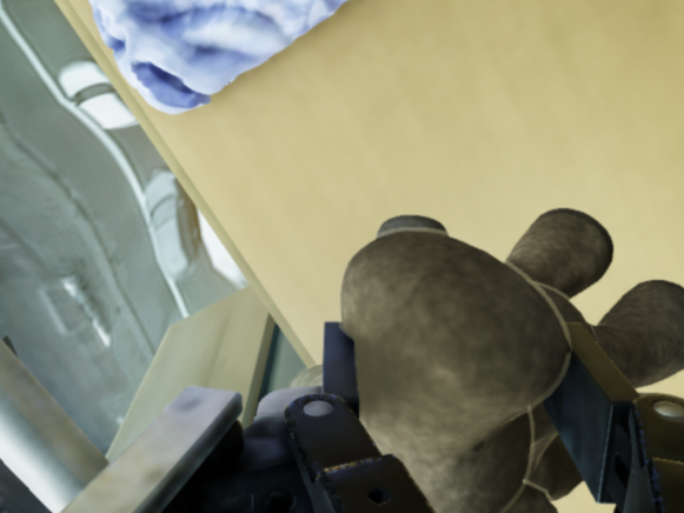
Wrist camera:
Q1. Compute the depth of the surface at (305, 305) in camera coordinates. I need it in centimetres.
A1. 52.1 cm, roughly.

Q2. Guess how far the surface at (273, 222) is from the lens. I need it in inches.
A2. I'd say 19.4 in.

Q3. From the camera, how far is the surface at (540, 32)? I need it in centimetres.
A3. Depth: 43.7 cm.

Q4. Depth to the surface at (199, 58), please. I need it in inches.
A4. It's roughly 16.2 in from the lens.

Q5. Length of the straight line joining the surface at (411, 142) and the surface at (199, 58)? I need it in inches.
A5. It comes to 5.8 in.

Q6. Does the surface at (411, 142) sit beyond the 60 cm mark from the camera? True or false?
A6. false

